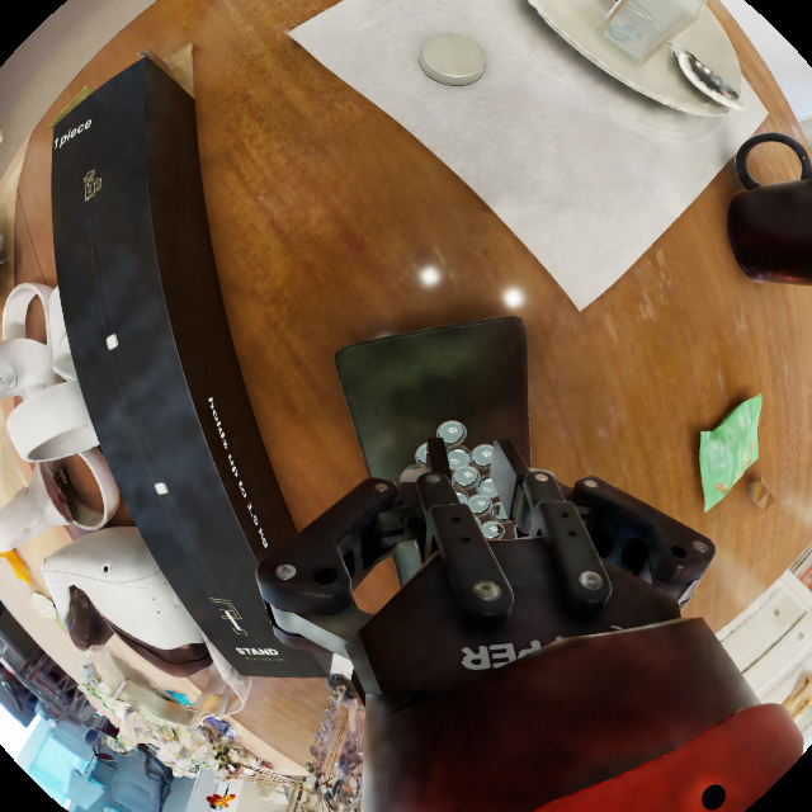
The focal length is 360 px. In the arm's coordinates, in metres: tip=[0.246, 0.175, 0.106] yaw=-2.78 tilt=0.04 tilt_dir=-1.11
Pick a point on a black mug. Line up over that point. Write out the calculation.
Black mug: at (770, 244)
Going straight down, the gripper lands at: (455, 427)
Error right in the image ≈ 0.228 m
Error up in the image ≈ 0.146 m
Image right, in the arm's axes = (cos(yaw), sin(yaw)) = (cos(-2.78), sin(-2.78)) = (-0.935, -0.354)
Image up, in the arm's axes = (-sin(yaw), cos(yaw)) = (0.354, -0.935)
Move = error right * image right + error up * image up = 0.228 * (-0.935, -0.354) + 0.146 * (0.354, -0.935) = (-0.161, -0.217) m
New position = tip + move = (0.246, 0.175) + (-0.161, -0.217) = (0.085, -0.042) m
Length of the move = sqrt((-0.161)^2 + (-0.217)^2) = 0.270 m
Already lined up (within 0.02 m)? 0.270 >= 0.02, so no
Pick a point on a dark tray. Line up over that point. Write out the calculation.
Dark tray: at (399, 382)
Going straight down, the gripper lands at: (455, 427)
Error right in the image ≈ -0.033 m
Error up in the image ≈ 0.026 m
Image right, in the arm's axes = (cos(yaw), sin(yaw)) = (cos(-2.78), sin(-2.78)) = (-0.935, -0.354)
Image up, in the arm's axes = (-sin(yaw), cos(yaw)) = (0.354, -0.935)
Move = error right * image right + error up * image up = -0.033 * (-0.935, -0.354) + 0.026 * (0.354, -0.935) = (0.040, -0.013) m
New position = tip + move = (0.246, 0.175) + (0.040, -0.013) = (0.286, 0.162) m
Length of the move = sqrt(0.040^2 + (-0.013)^2) = 0.042 m
Already lined up (within 0.02 m)? 0.042 >= 0.02, so no
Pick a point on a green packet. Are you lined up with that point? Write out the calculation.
Green packet: at (723, 471)
Going straight down, the gripper lands at: (455, 427)
Error right in the image ≈ 0.239 m
Error up in the image ≈ -0.038 m
Image right, in the arm's axes = (cos(yaw), sin(yaw)) = (cos(-2.78), sin(-2.78)) = (-0.935, -0.354)
Image up, in the arm's axes = (-sin(yaw), cos(yaw)) = (0.354, -0.935)
Move = error right * image right + error up * image up = 0.239 * (-0.935, -0.354) + (-0.038) * (0.354, -0.935) = (-0.237, -0.049) m
New position = tip + move = (0.246, 0.175) + (-0.237, -0.049) = (0.009, 0.126) m
Length of the move = sqrt((-0.237)^2 + (-0.049)^2) = 0.242 m
Lined up (within 0.02 m)? 0.242 >= 0.02, so no
